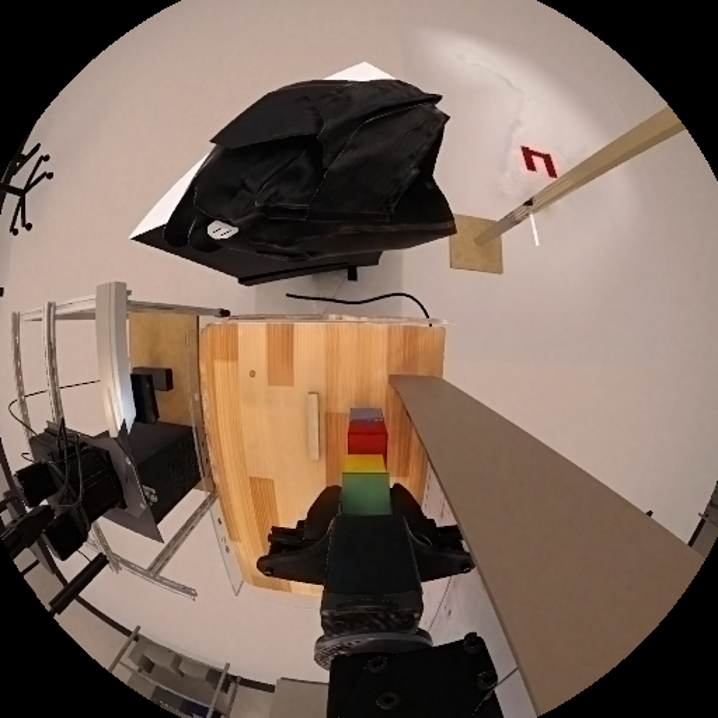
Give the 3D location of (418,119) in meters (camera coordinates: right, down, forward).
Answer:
(0.066, -0.265, 0.220)

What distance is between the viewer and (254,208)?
0.815 feet

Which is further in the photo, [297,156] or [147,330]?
[147,330]

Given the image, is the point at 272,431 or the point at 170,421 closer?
the point at 272,431

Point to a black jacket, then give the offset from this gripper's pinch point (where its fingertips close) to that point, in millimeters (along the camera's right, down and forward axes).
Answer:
[372, 184], offset (8, -248, 55)

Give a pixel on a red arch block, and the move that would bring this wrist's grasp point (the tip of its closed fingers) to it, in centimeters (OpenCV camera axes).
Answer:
(359, 438), offset (-0.3, -3.1, 3.5)

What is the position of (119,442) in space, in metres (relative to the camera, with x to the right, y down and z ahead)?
(-0.285, 0.100, 0.231)

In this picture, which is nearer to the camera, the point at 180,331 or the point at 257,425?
the point at 257,425

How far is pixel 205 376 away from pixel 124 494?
21.4 cm

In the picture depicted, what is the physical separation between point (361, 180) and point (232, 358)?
0.708 feet

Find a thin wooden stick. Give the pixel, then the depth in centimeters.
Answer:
[314,443], 26.5 centimeters

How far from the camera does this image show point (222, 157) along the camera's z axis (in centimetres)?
23.2

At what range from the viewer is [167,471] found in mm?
498

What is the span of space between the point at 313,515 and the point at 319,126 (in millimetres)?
342

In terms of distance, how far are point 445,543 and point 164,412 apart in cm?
81.4

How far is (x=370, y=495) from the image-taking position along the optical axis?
0.497 ft

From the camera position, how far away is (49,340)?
0.238m

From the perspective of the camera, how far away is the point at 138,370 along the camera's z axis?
60.2 cm

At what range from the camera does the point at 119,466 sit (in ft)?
0.762

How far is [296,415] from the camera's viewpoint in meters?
0.272
